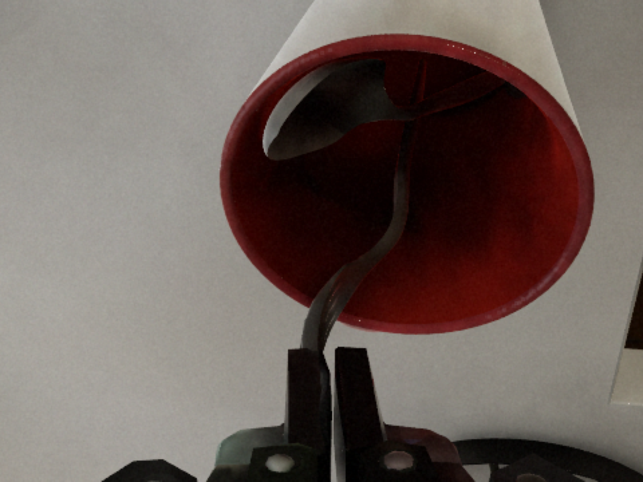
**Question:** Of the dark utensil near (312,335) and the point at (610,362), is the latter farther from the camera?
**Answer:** Yes.

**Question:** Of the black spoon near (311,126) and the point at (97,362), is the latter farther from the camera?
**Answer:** Yes.

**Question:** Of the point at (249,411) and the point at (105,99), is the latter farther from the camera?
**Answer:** No.

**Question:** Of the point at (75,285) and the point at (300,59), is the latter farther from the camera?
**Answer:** No.

